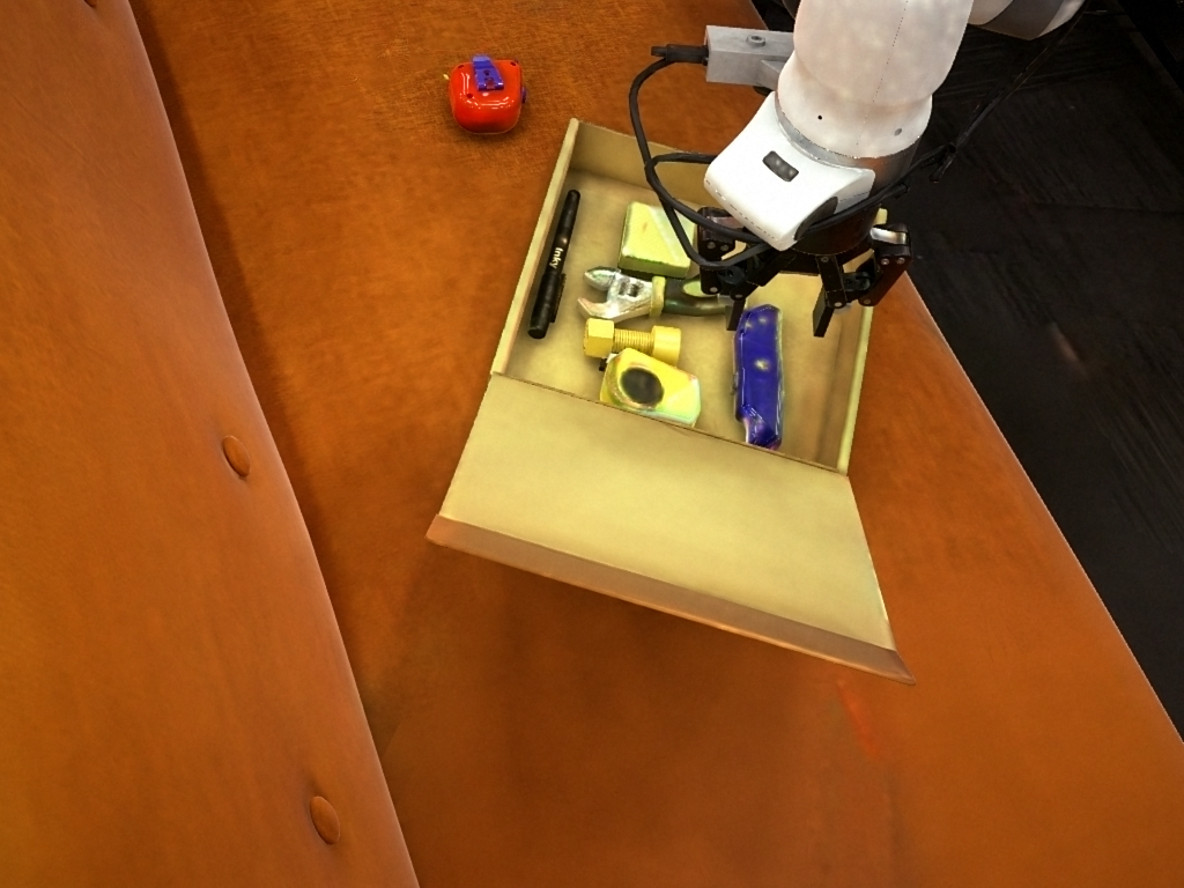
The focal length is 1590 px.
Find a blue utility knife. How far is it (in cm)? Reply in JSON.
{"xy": [761, 322], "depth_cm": 114.6}
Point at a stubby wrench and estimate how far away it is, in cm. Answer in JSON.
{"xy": [623, 294], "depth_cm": 114.3}
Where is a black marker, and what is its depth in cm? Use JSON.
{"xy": [554, 267], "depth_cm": 114.5}
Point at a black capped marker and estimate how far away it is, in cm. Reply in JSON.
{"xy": [545, 301], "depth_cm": 112.7}
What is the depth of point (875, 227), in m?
1.02
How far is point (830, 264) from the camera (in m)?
1.01
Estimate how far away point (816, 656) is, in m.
0.78
